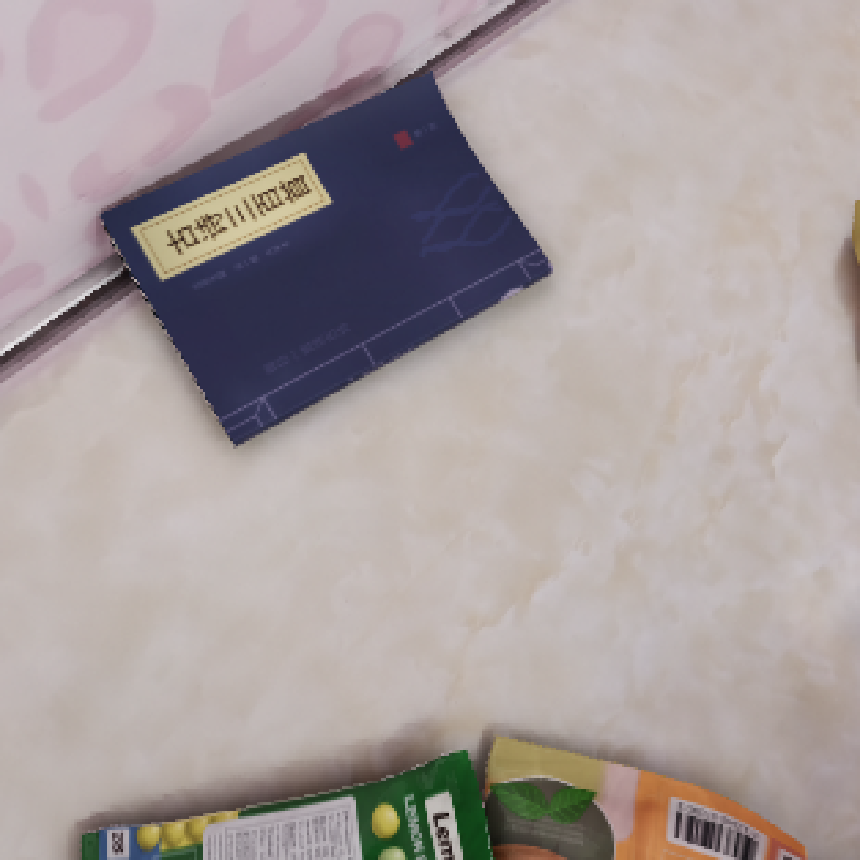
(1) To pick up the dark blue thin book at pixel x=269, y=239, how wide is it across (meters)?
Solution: About 0.129 meters
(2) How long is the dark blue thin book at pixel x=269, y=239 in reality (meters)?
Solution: About 0.183 meters
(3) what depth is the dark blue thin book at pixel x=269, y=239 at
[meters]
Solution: About 0.472 meters
